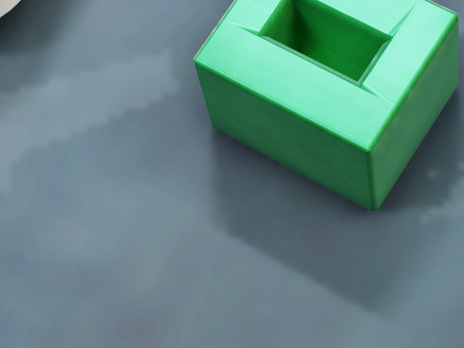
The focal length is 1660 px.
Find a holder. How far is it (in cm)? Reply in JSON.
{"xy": [362, 65], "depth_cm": 42.8}
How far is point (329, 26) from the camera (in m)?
0.42
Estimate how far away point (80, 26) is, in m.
0.47
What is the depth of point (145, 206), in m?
0.44
